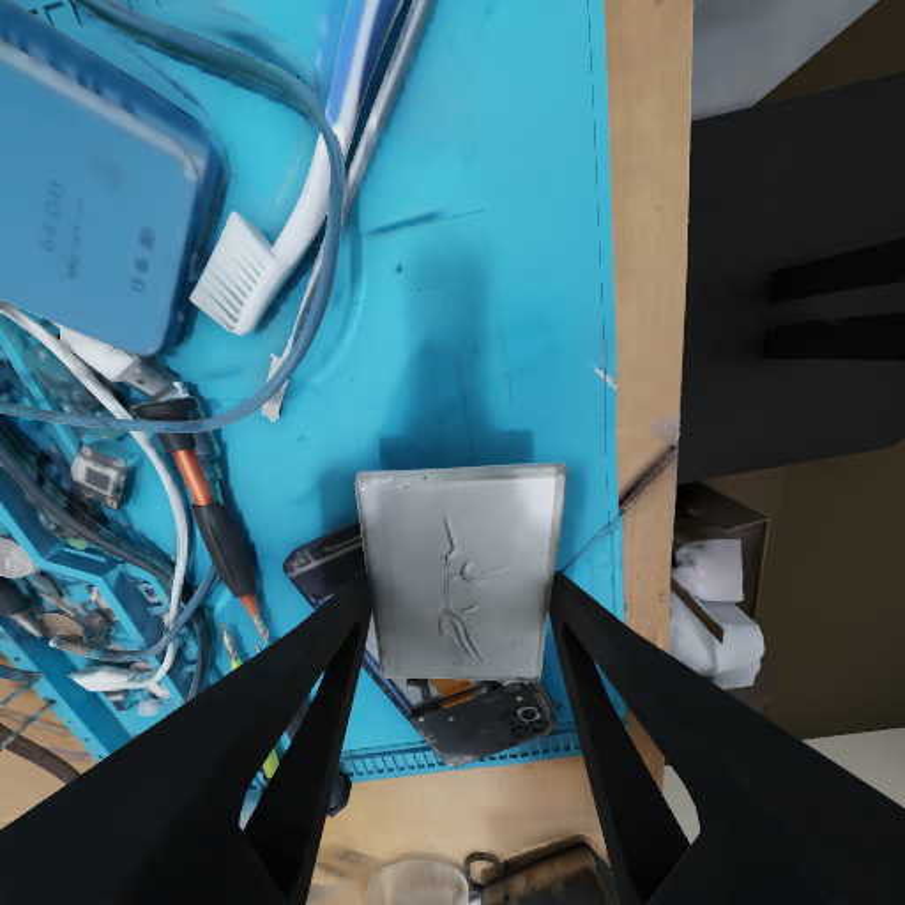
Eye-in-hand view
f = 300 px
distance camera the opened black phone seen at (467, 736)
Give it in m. About 0.166 m
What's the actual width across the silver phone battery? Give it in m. About 0.059 m
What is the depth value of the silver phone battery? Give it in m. About 0.095 m
